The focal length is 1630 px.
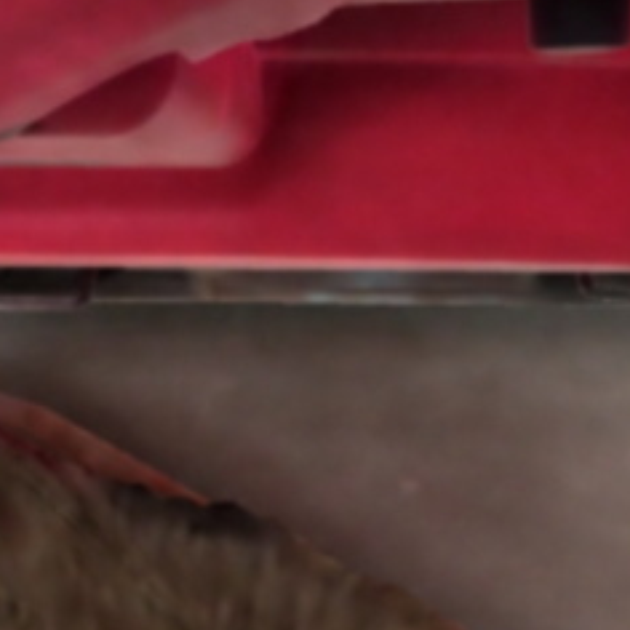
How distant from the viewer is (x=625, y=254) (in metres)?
0.17

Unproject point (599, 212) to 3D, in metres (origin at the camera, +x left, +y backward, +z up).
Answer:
(-0.030, -0.172, 0.011)

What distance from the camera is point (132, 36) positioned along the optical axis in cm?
9.5

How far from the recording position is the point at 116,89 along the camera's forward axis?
0.339 ft

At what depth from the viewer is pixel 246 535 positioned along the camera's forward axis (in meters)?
0.18

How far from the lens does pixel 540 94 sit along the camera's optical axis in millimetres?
172

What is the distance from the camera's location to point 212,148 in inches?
5.63

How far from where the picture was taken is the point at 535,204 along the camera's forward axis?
6.78 inches

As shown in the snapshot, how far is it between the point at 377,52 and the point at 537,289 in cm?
5.6

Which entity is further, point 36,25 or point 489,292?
point 489,292

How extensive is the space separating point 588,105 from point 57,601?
0.08 meters

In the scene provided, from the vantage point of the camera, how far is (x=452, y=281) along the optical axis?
0.689 feet

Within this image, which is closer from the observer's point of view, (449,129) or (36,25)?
(36,25)

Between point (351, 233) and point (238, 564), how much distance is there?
41 mm

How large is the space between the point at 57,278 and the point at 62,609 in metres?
0.05

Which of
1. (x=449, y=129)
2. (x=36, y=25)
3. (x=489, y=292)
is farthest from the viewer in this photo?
(x=489, y=292)

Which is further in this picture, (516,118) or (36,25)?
(516,118)

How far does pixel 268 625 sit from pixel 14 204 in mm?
54

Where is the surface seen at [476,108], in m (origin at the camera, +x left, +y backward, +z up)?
(-0.017, -0.171, 0.022)

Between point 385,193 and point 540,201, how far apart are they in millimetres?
17

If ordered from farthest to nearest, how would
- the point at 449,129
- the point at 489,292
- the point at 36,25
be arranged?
the point at 489,292, the point at 449,129, the point at 36,25

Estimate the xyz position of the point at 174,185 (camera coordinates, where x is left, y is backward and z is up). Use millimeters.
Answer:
(15, -171, 13)

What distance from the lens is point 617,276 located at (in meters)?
0.21
